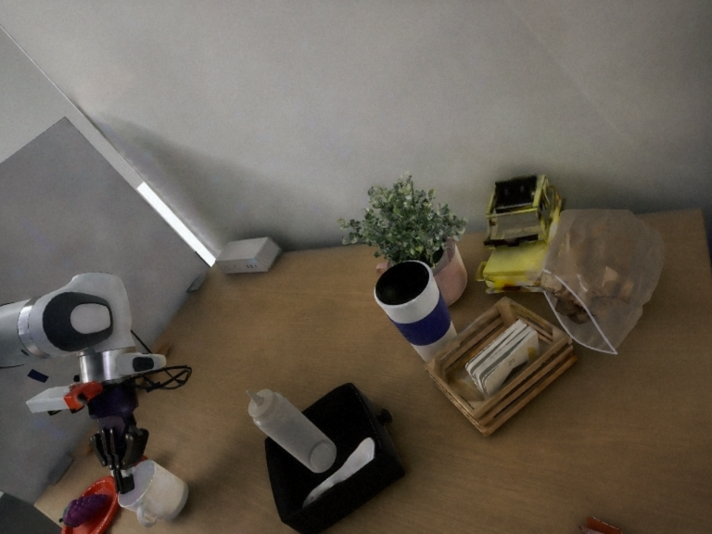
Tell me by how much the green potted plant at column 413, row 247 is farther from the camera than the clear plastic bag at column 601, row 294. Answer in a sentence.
Compared with the clear plastic bag at column 601, row 294, the green potted plant at column 413, row 247 is farther from the lens by 6.2 inches.
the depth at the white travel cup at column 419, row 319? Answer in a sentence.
The estimated depth of the white travel cup at column 419, row 319 from the camera is 23.5 inches.
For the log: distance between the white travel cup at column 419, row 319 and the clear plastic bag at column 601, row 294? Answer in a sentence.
The estimated distance from the clear plastic bag at column 601, row 294 to the white travel cup at column 419, row 319 is 8.9 inches.
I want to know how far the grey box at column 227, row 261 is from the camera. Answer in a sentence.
The grey box at column 227, row 261 appears at a camera distance of 46.0 inches.
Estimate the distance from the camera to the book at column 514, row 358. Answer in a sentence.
The image puts the book at column 514, row 358 at a depth of 20.8 inches.
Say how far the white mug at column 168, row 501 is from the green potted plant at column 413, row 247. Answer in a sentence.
Between the white mug at column 168, row 501 and the green potted plant at column 413, row 247, the distance is 22.3 inches.
